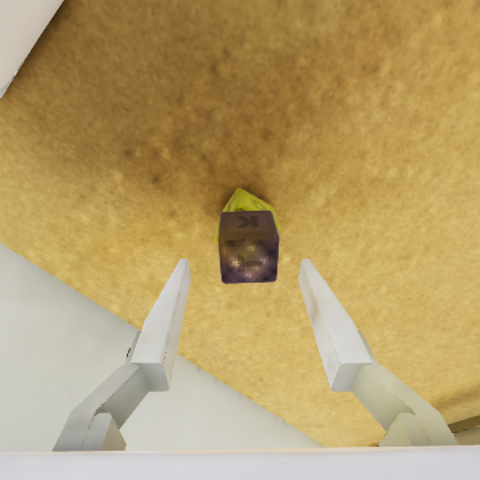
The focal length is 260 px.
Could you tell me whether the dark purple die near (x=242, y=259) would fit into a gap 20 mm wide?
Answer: Nope.
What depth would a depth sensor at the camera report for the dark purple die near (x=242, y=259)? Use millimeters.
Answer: 160
